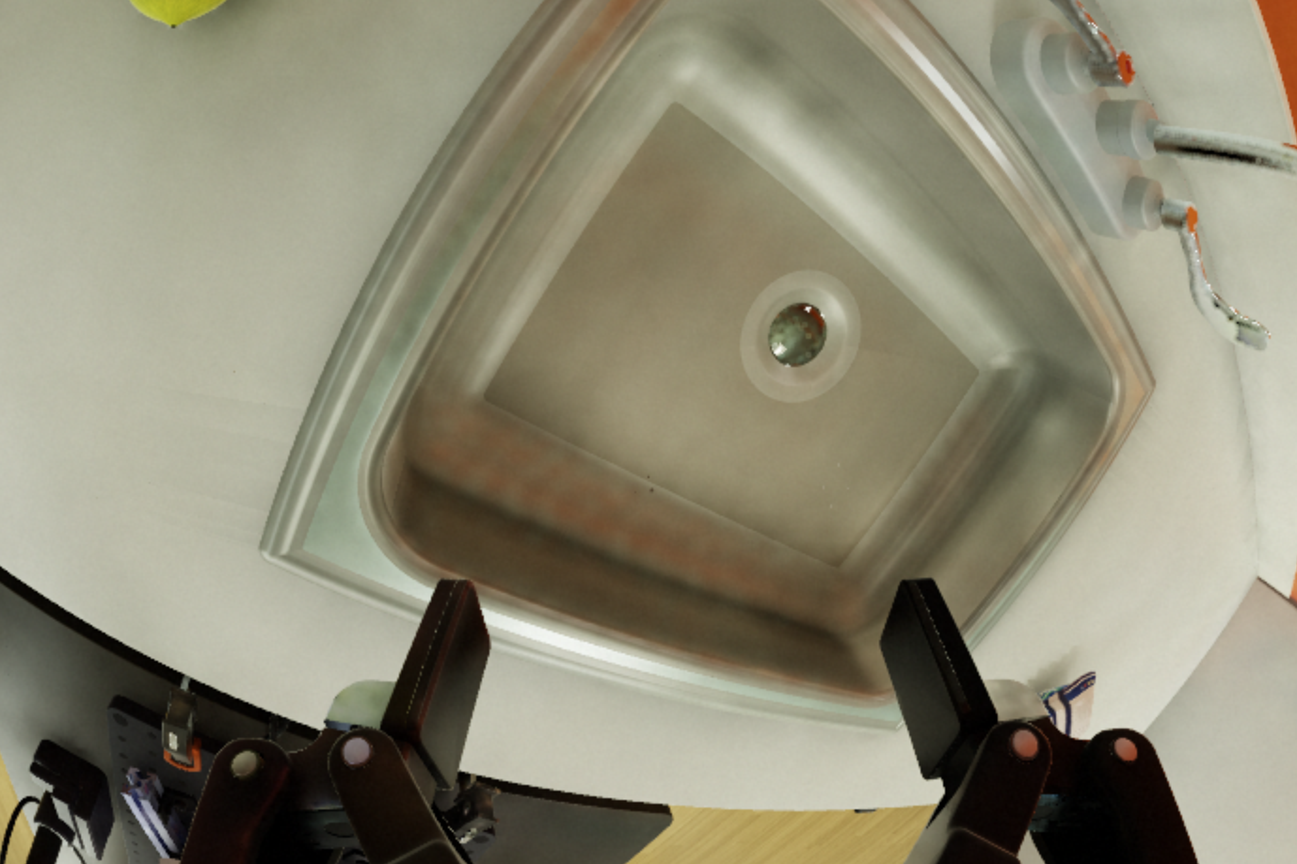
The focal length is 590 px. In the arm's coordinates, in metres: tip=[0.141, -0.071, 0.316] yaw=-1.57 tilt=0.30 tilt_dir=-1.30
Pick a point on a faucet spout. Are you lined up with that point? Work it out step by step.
Faucet spout: at (1166, 136)
Spot straight below the gripper: (561, 318)
Gap right in the picture ≈ 0.257 m
Gap up in the picture ≈ 0.129 m
Picture right, in the arm's axes = (cos(yaw), sin(yaw)) = (cos(-1.57), sin(-1.57)) = (0.001, -1.000)
Picture up, in the arm's axes = (-sin(yaw), cos(yaw)) = (1.000, 0.001)
Move = gap right × picture right + gap up × picture up = 0.257 × (0.001, -1.000) + 0.129 × (1.000, 0.001) = (0.129, -0.257) m
New position = tip + move = (0.141, -0.071) + (0.129, -0.257) = (0.270, -0.328) m
Length of the move = √(0.129² + (-0.257)²) = 0.288 m
Lined up (within 0.02 m)? 0.288 ≥ 0.02, so no
